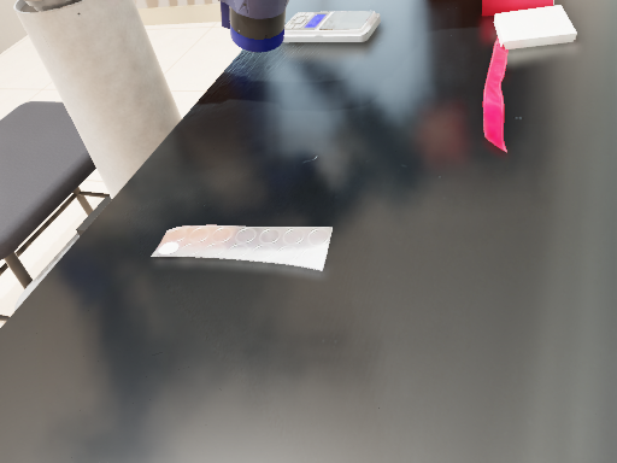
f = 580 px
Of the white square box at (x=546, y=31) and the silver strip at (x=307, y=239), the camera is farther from the white square box.
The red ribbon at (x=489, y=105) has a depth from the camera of 54.6 centimeters.
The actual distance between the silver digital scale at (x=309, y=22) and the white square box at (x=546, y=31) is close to 28.4 centimeters.
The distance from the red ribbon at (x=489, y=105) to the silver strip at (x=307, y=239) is 22.7 centimeters.
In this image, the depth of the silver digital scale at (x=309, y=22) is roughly 73.9 centimeters.
